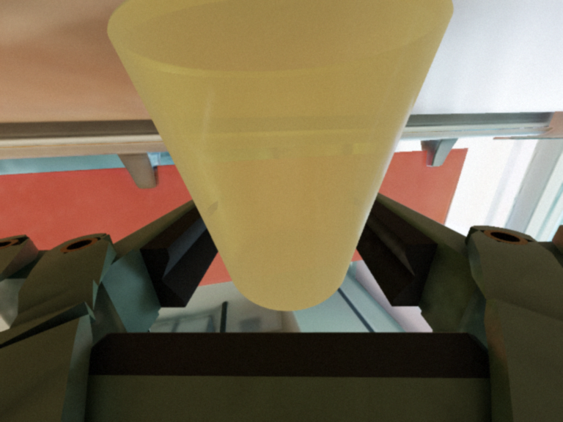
The distance between the lens and the spot at pixel [523, 270] is 0.030 metres.
The distance between the lens and the spot at pixel [426, 341] is 0.024 metres.
Taking the spot at pixel [481, 376] as the reference, the spot at pixel [127, 262] is farther away by 0.025 metres.
As the crow flies, the spot at pixel [481, 376] to the spot at pixel [23, 373] is 0.047 metres.
